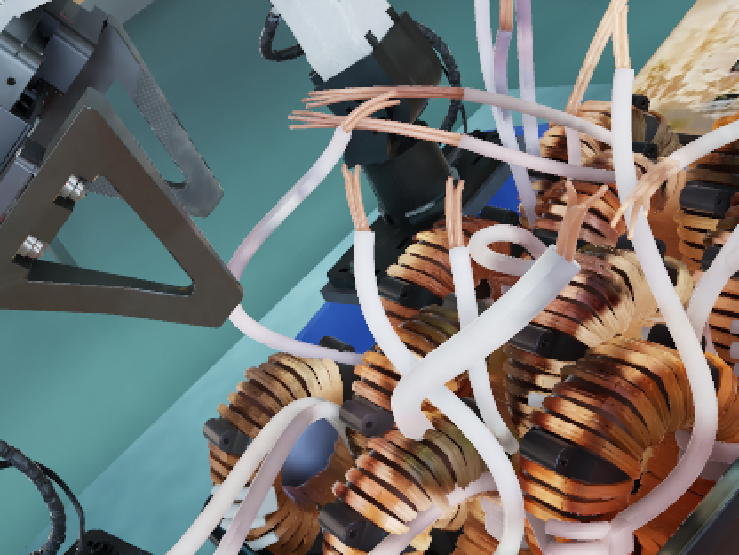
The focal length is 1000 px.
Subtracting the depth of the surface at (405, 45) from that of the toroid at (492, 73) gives -20 cm.
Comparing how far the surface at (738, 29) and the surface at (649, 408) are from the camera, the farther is the surface at (738, 29).
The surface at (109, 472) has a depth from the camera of 222 cm.
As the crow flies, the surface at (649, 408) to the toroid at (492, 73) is 23 cm.
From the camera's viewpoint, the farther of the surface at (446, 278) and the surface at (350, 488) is the surface at (446, 278).
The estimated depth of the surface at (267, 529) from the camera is 50 cm.
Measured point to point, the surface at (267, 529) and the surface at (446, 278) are 16 cm apart.
